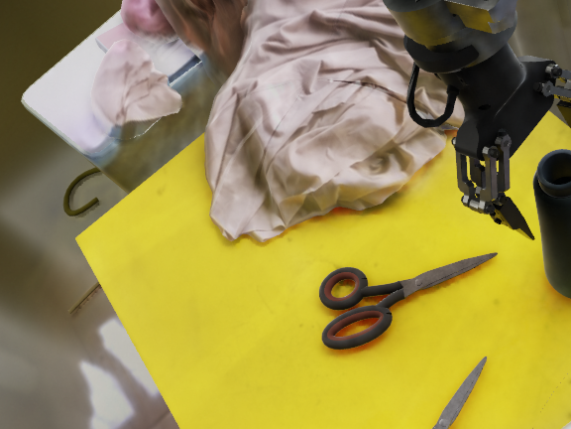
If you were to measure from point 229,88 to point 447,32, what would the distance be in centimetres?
47.0

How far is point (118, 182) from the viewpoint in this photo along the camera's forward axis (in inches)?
46.41

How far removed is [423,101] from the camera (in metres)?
0.90

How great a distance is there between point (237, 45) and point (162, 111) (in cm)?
13.1

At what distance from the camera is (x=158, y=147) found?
115.9cm

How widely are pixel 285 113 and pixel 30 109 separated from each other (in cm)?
45.7

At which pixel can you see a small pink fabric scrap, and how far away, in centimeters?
(126, 92), 109.5 centimeters

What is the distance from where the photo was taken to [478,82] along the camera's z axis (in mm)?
576

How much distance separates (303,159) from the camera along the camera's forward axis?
903mm

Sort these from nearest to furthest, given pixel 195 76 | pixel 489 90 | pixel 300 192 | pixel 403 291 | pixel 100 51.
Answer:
pixel 489 90 < pixel 403 291 < pixel 300 192 < pixel 195 76 < pixel 100 51

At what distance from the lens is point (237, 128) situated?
966mm

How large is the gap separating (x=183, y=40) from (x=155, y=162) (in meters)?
0.17

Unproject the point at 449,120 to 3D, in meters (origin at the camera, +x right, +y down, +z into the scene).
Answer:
(0.172, -0.098, 0.896)

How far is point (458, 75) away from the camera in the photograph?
57.1cm

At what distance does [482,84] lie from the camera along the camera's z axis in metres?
0.58

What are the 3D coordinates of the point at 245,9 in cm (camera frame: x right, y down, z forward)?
(-4.7, -23.9, 100.4)

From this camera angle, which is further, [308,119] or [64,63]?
[64,63]

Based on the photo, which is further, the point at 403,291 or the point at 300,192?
the point at 300,192
